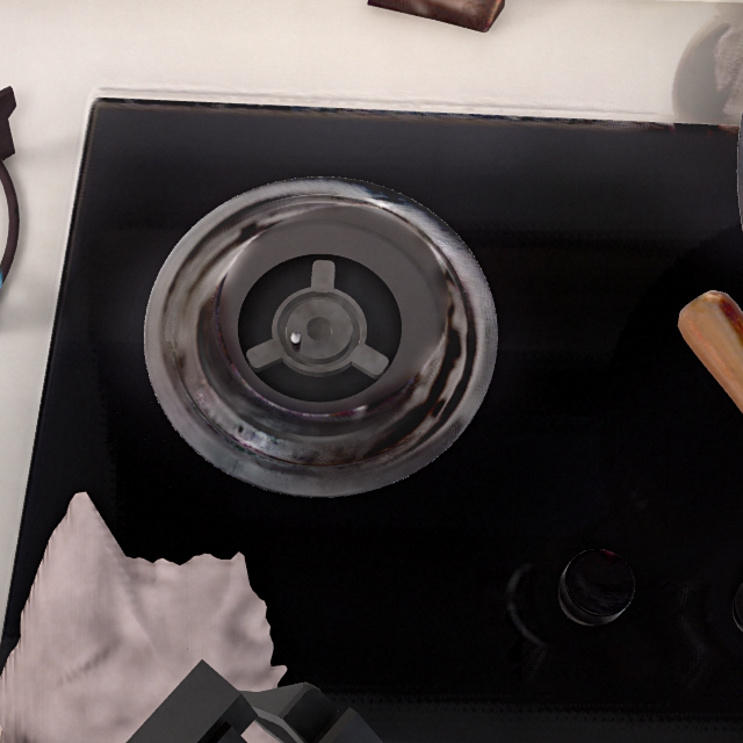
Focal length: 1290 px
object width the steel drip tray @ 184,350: 21.5 cm
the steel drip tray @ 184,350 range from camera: 79.0 cm
